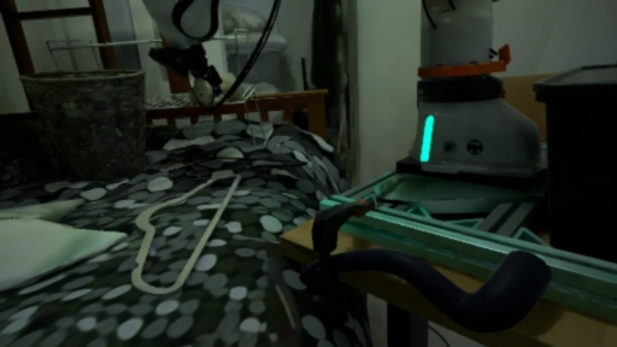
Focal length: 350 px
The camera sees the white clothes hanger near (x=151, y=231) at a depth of 54.3 centimetres.
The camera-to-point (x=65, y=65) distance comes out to 219.9 centimetres.
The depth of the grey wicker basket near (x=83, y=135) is 86.4 centimetres.
